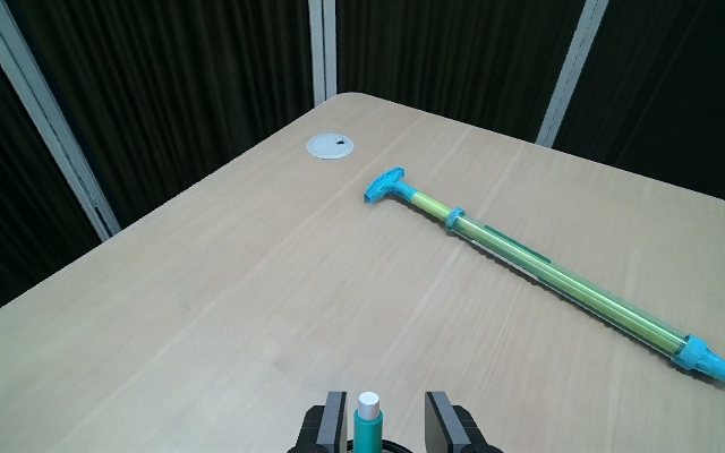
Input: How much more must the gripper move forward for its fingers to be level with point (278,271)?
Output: 31.1 cm
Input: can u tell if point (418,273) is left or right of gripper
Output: right
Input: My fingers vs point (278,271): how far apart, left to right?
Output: left: 10.4 cm
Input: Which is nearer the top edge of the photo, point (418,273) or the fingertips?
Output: point (418,273)
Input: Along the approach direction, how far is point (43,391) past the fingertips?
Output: 20.3 cm
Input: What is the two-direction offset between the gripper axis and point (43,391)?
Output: left: 28.5 cm / down: 7.9 cm
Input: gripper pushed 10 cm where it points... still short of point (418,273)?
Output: yes
